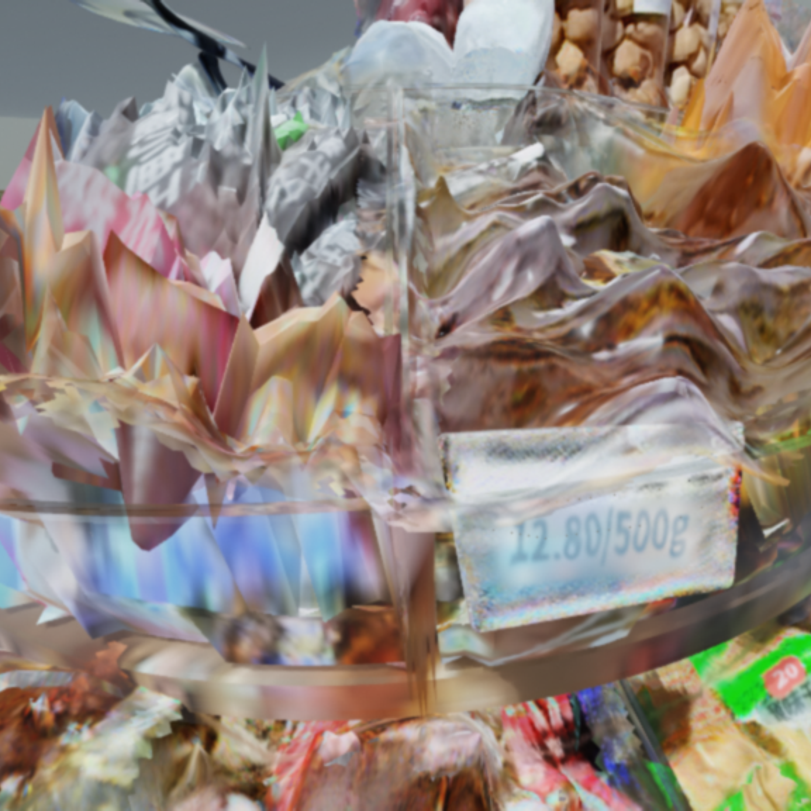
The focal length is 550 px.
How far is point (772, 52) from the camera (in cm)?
29.1
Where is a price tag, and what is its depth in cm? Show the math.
Pixel: (532, 565)
Opposite edges: (461, 582), (736, 543)
Span in the image = sqrt((736 - 461)^2 + (582 - 543)^2) = 278 px
True span ≈ 7.8 cm
Depth = focal length * true span / span in the image = 550 * 7.8 / 278 = 15.4 cm
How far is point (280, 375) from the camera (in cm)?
13.3
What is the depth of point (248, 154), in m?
0.210
